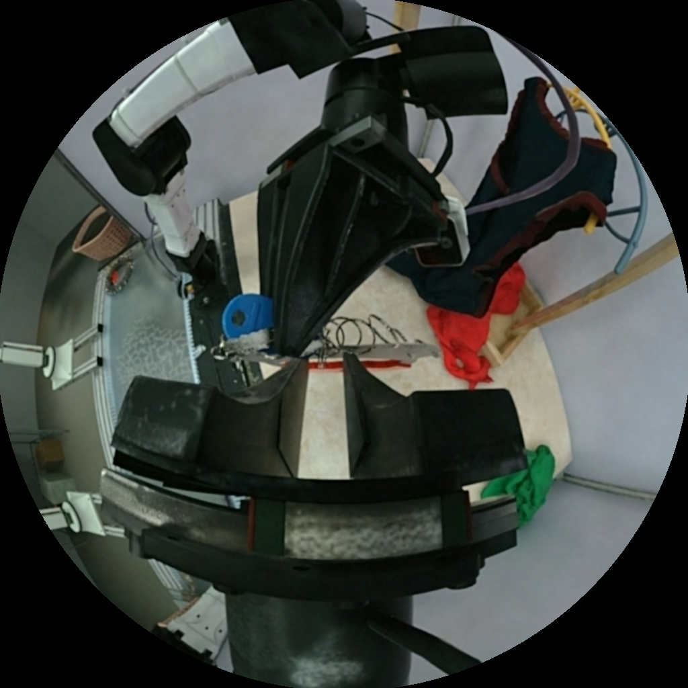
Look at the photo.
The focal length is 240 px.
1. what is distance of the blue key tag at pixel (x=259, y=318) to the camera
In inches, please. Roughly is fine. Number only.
4
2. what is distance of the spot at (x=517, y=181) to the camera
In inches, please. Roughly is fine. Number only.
9
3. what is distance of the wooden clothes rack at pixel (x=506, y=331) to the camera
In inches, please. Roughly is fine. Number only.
19
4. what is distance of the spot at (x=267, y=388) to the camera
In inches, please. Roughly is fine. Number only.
3
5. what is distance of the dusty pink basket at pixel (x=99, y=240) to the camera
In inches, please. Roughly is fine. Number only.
18
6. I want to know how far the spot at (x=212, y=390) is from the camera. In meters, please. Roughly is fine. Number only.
0.03
